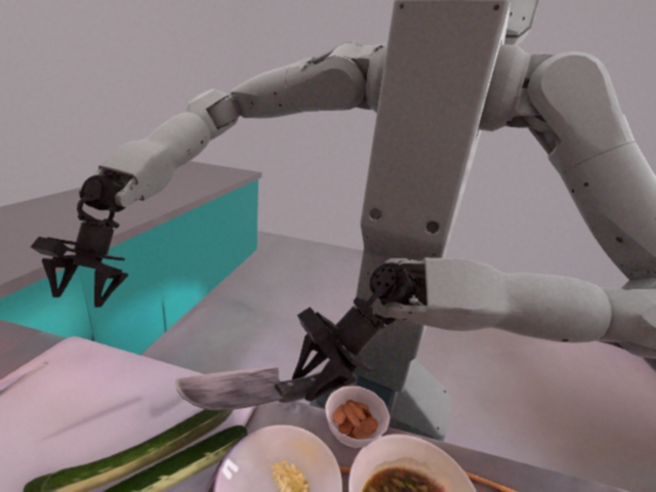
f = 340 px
depth of the sausage slice located at 363,431 (centimetres) ... 60.7
depth at the surface at 27,370 (centimetres) ... 66.2
the surface at 573,160 distance to camera (centimetres) ... 59.0
